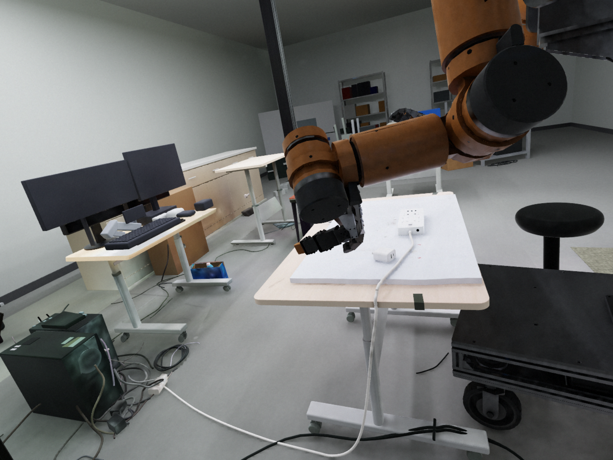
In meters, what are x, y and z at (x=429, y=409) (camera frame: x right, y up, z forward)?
(0.460, -0.671, 1.244)

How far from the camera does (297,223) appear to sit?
3.097 m

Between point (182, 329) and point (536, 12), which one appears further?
point (182, 329)

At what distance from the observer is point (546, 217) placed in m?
1.389

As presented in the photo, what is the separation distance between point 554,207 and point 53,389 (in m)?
2.339

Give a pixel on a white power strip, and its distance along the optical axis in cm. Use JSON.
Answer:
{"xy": [412, 225], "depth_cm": 112.7}

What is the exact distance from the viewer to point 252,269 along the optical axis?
277.9 cm

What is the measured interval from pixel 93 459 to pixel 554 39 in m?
1.996

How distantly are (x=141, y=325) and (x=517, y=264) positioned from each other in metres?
2.380

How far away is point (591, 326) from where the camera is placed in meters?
0.954

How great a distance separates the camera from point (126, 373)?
1.757m

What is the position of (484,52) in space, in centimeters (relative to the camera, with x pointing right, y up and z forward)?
(23.3, 23.1, 43.6)

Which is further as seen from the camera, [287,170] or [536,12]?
[536,12]

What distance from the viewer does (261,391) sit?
4.835 feet

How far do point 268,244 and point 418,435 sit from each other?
236.8 centimetres

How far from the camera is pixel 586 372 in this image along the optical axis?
32.68 inches

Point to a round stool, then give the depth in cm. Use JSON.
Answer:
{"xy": [542, 223], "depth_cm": 136.6}

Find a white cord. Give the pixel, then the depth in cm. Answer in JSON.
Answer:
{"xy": [301, 448], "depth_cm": 117.7}

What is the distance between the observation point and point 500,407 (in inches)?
42.44

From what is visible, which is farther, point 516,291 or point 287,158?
point 516,291
